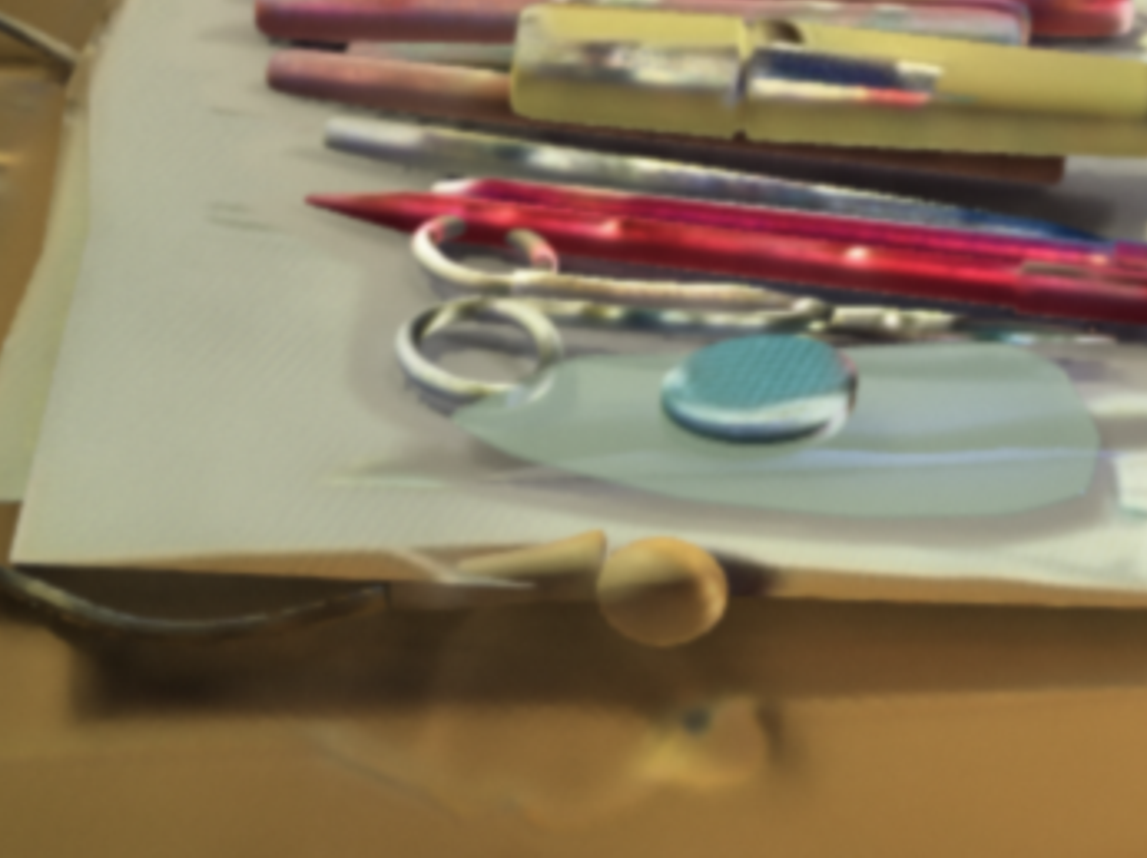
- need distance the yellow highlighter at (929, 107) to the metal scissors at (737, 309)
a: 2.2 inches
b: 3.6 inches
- a
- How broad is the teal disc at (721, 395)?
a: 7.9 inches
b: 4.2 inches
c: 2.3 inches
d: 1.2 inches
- d
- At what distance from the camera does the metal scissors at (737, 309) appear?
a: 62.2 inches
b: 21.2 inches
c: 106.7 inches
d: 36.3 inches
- b
